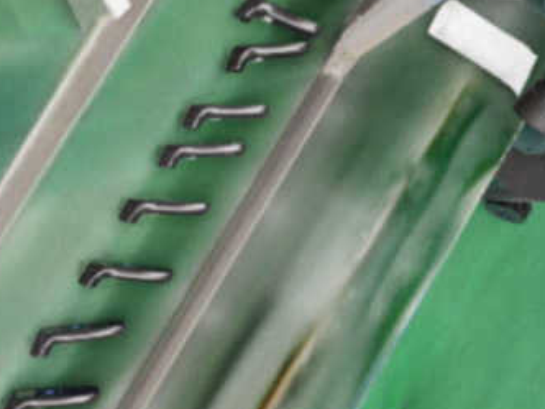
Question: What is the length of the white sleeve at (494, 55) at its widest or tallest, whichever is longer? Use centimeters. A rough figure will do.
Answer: That's around 21 cm.

